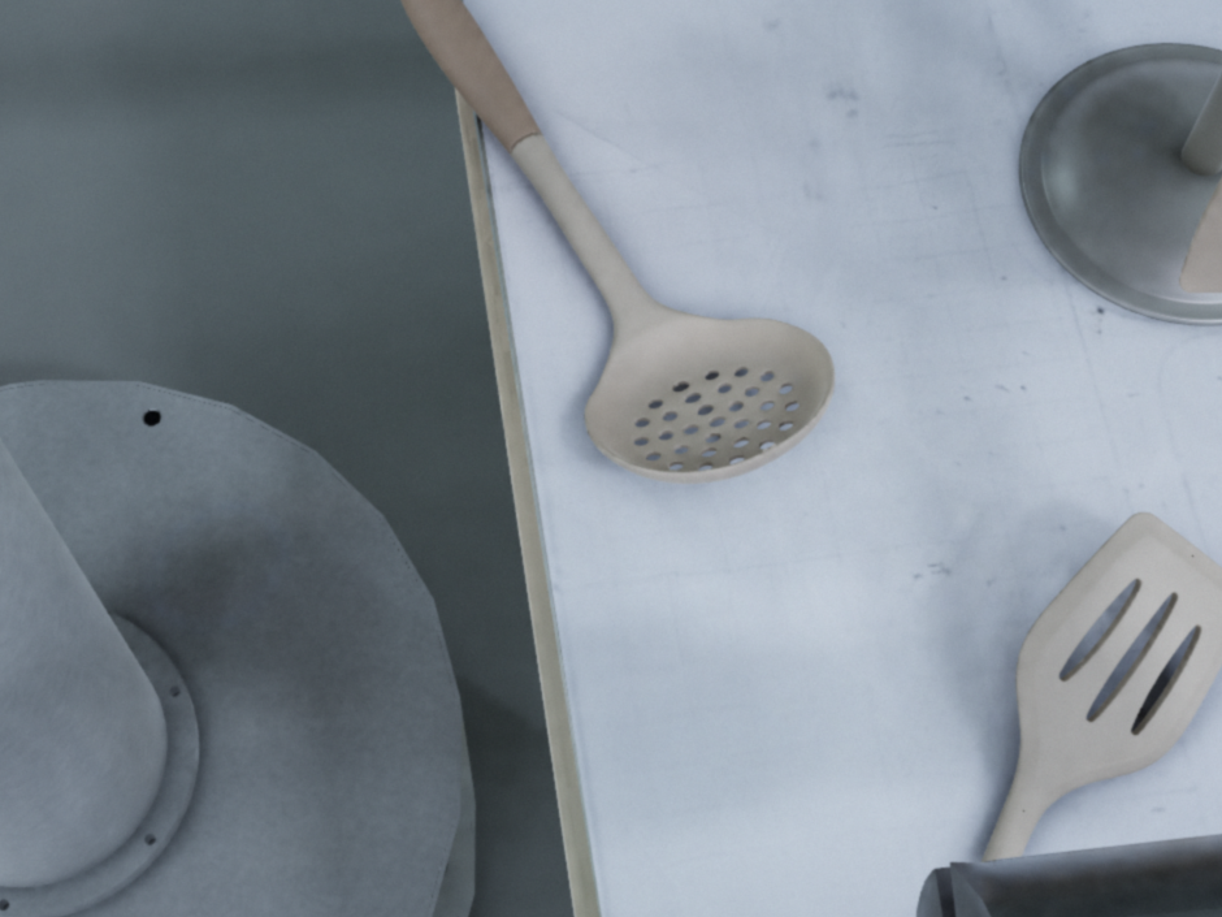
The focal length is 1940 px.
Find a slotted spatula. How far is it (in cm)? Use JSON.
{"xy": [1110, 747], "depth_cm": 76.1}
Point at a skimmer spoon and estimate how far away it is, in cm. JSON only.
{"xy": [666, 359], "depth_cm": 84.5}
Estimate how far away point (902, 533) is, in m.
0.813
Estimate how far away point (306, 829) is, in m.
1.136
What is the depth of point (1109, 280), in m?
0.855
